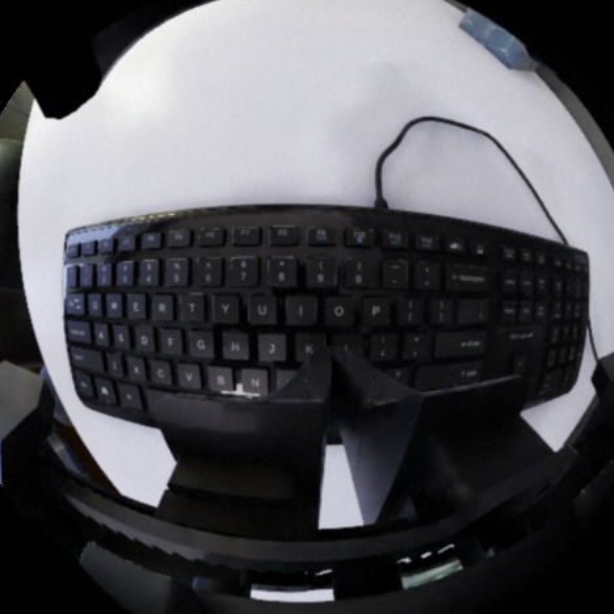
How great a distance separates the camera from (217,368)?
0.124 meters

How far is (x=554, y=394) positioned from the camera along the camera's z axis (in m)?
0.134

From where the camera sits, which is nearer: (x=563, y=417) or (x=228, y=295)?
(x=228, y=295)

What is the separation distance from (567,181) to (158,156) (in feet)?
1.377

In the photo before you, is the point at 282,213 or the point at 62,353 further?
the point at 62,353

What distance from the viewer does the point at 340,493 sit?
143 mm

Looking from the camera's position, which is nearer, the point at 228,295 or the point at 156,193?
the point at 228,295

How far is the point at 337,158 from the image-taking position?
5.73 inches

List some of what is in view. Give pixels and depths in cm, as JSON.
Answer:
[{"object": "keyboard cable", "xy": [437, 120], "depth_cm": 13.7}]

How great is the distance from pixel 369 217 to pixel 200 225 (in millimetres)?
90

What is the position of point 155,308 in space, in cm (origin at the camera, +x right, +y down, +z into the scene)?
(-8.3, 0.2, 12.1)

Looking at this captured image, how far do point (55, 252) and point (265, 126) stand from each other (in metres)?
0.216

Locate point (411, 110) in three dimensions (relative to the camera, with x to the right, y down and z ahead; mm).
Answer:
(84, -159, 147)

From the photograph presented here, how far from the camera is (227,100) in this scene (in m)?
0.146

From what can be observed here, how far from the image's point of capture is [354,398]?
6.7 centimetres

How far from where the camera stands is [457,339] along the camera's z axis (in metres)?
0.124

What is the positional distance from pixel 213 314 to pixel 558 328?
0.800 ft

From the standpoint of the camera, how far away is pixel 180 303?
12.4 centimetres
